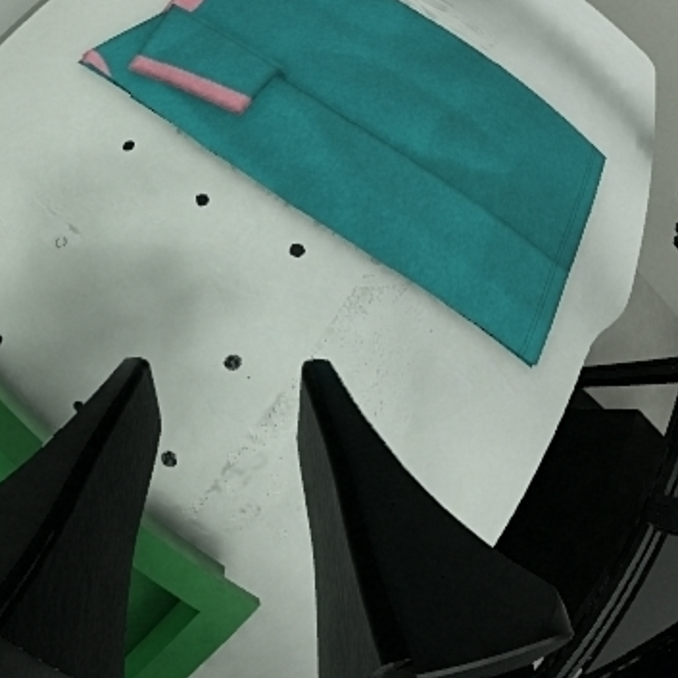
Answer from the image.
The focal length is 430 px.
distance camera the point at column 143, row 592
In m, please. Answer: 0.225 m
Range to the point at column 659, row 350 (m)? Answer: 1.314 m
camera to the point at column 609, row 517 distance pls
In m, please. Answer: 0.574 m
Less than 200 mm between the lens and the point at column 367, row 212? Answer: no
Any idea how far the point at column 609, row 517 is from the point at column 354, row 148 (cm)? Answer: 67.4 cm
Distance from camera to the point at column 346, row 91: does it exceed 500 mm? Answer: no
